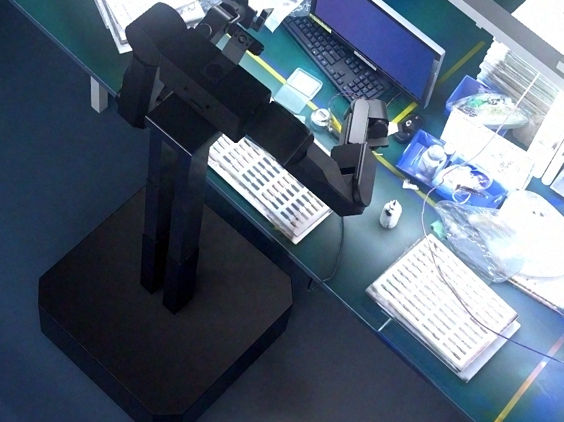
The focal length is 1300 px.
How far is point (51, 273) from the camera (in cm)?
395.0
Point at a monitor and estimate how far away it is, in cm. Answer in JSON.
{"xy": [333, 5], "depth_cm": 366.8}
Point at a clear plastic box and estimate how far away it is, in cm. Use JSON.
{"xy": [298, 98], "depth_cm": 373.3}
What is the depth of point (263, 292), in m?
3.965
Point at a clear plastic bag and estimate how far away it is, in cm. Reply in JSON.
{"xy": [502, 234], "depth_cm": 347.9}
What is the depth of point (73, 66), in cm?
463.6
